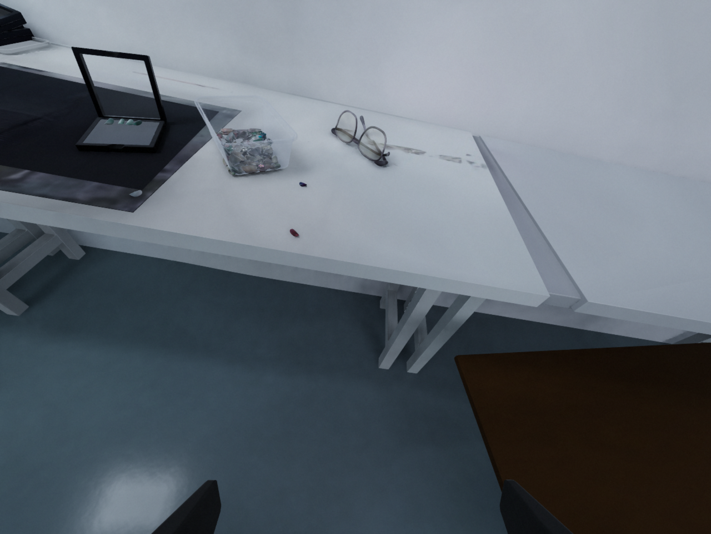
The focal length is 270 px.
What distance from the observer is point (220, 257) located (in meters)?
1.117

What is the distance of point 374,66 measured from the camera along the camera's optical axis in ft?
1.936

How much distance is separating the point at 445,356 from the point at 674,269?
76.3 centimetres

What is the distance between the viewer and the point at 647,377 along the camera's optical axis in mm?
635

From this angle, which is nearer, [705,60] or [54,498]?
[705,60]

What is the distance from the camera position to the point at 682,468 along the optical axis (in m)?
0.512

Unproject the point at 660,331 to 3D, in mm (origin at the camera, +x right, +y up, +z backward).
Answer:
(1429, -303, -1253)

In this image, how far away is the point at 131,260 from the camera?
1135 mm

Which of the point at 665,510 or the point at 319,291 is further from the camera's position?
the point at 319,291

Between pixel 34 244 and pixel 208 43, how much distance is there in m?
0.986

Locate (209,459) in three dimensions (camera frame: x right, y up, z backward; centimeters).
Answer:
(-41.1, -54.1, -75.3)

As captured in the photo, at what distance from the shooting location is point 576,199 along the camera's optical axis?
52.2cm

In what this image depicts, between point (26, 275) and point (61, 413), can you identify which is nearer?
point (61, 413)

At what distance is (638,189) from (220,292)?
1.325m

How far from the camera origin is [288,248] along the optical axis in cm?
31.4

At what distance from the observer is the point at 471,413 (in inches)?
37.35

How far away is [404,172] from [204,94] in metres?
0.452
